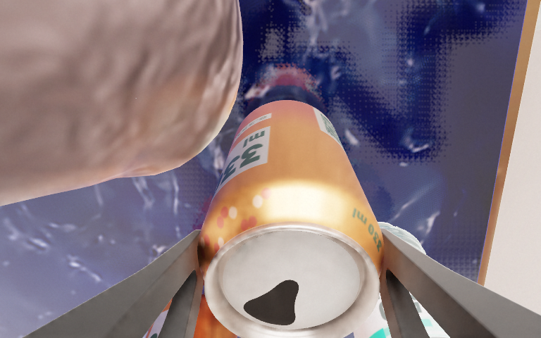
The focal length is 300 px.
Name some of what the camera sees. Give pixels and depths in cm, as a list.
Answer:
- orange can (256, 236): 9.0 cm

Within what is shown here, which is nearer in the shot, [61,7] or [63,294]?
[61,7]

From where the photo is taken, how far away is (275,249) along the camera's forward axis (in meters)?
0.092

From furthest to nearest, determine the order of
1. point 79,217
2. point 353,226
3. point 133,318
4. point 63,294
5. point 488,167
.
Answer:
point 63,294
point 79,217
point 488,167
point 353,226
point 133,318

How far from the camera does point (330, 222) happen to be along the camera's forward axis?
8.8 centimetres

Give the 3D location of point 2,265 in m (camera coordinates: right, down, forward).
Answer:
(-0.244, 0.088, 0.277)

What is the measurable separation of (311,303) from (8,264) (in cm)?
30.9

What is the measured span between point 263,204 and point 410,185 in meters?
0.170

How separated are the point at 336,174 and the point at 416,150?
0.443 ft

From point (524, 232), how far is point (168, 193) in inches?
56.26

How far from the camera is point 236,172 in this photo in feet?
0.362

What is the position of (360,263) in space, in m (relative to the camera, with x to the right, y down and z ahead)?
(0.028, 0.029, 0.095)

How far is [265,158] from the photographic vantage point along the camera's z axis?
10.9cm

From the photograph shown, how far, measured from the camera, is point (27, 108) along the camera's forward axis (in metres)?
0.047

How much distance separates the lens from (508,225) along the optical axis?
1160 mm

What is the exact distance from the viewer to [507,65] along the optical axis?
0.605ft

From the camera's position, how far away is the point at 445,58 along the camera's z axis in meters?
0.184

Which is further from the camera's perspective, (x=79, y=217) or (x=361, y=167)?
(x=79, y=217)
